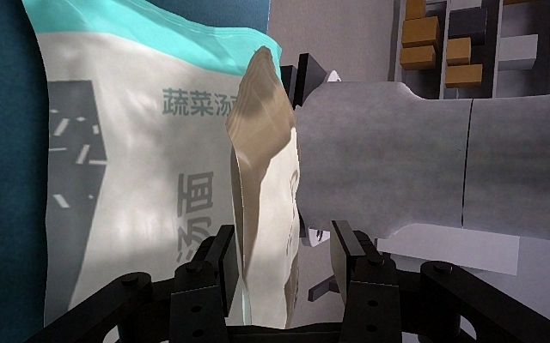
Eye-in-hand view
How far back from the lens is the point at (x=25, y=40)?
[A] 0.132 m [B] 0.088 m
[A]
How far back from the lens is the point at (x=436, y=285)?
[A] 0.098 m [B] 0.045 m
[A]
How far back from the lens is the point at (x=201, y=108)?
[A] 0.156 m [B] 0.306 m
[A]
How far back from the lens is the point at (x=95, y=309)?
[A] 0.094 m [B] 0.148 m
[A]
